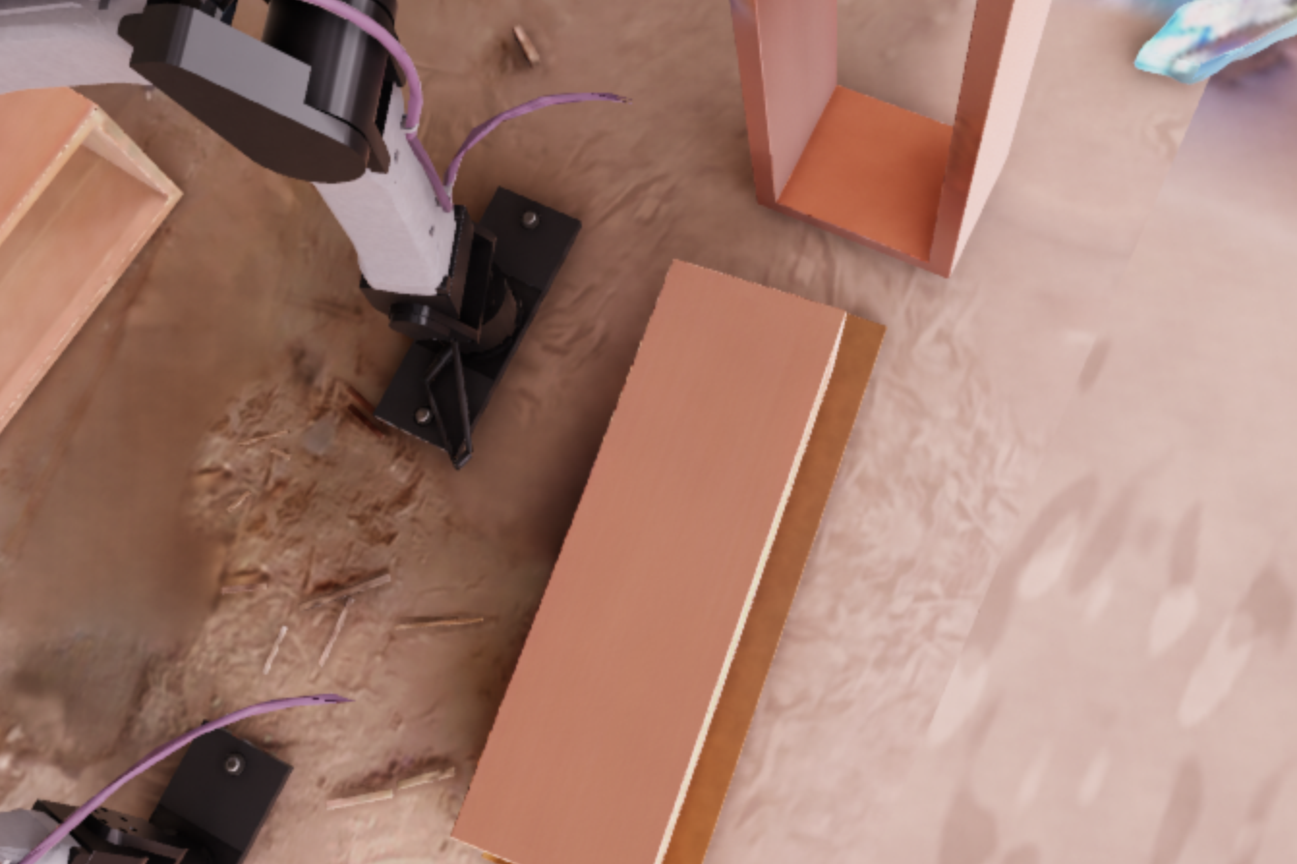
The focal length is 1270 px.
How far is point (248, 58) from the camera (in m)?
0.57
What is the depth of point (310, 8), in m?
0.61
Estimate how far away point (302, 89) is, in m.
0.59
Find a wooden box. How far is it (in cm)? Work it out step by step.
Position in the image: (681, 497)
Edge pixels: (562, 543), (747, 615)
Span in the image = √((747 - 562)² + (615 - 543)²) = 199 px
Real span ≈ 12.0 cm
Depth = focal length × real span / span in the image = 1270 × 12.0 / 199 = 76.6 cm
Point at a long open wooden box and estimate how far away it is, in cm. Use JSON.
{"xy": [861, 145], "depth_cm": 96.7}
